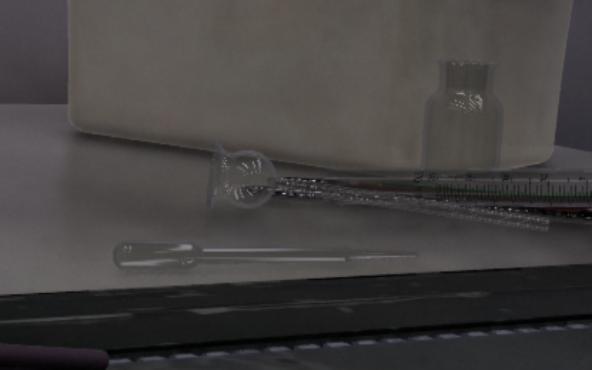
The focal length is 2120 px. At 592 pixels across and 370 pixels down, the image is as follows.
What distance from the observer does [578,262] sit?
0.973 meters

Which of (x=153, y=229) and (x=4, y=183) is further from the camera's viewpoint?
(x=4, y=183)

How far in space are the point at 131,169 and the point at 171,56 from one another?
0.131m

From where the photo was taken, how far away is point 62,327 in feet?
2.347

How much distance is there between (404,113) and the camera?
1.241 metres

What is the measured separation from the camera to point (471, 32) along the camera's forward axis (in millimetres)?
1259

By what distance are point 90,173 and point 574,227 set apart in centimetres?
28.0

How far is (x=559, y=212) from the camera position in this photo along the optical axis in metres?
1.120

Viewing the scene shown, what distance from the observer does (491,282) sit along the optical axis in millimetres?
881

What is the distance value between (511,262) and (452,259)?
0.088 feet

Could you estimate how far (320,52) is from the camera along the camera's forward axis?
1.263 m

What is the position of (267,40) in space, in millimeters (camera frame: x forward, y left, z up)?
(1285, 17, 87)

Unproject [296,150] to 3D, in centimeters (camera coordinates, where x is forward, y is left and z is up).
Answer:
(128.2, 0.0, 2.1)

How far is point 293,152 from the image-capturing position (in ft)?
4.212

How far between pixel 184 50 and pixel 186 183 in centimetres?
17.3
